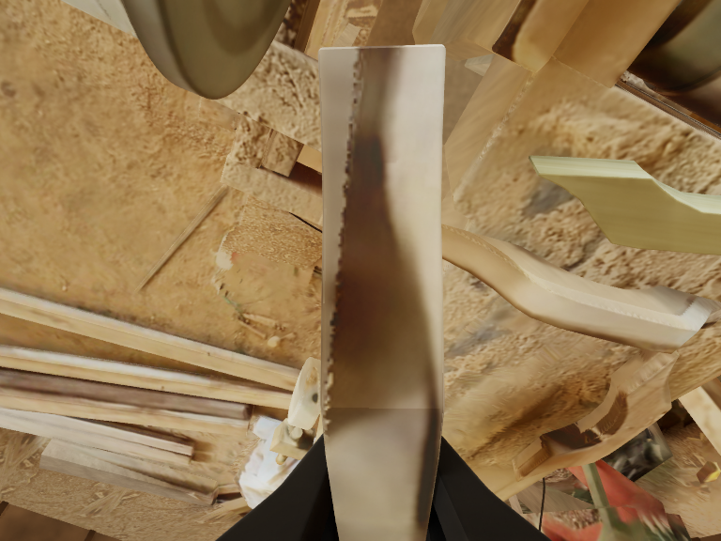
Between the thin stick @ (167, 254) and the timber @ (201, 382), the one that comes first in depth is the thin stick.
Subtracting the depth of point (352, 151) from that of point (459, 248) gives 163 millimetres.
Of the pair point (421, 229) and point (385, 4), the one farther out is point (385, 4).
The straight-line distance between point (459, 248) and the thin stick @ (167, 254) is 1407 millimetres.
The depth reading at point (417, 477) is 76 millimetres.
